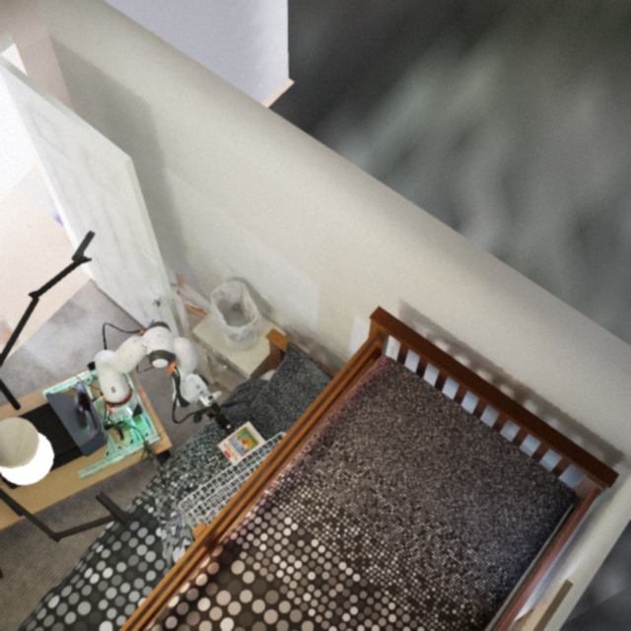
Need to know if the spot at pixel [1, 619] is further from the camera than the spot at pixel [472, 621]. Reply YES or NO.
YES.

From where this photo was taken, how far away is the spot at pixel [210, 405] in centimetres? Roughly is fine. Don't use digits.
Four hundred thirty-seven centimetres.

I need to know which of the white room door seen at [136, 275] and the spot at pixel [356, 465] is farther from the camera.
The white room door seen at [136, 275].

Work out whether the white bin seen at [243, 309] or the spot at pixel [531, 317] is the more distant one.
The white bin seen at [243, 309].

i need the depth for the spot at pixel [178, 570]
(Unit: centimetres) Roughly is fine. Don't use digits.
Three hundred eighteen centimetres.

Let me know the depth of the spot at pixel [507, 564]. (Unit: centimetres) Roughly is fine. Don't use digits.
Three hundred thirty-two centimetres.

